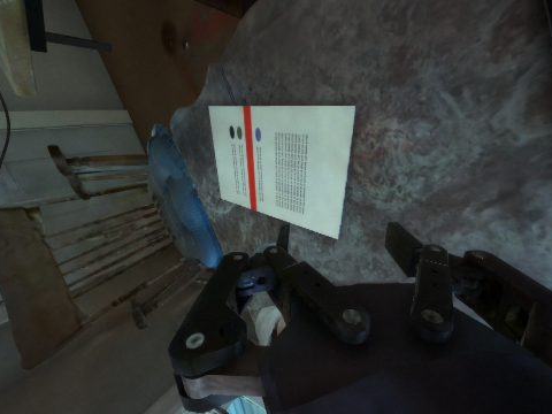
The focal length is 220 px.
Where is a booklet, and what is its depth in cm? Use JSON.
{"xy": [305, 161], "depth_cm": 26.3}
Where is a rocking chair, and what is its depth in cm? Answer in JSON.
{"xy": [58, 315], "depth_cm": 70.3}
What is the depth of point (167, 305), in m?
1.49
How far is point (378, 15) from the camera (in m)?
0.18
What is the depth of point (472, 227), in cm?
19.2
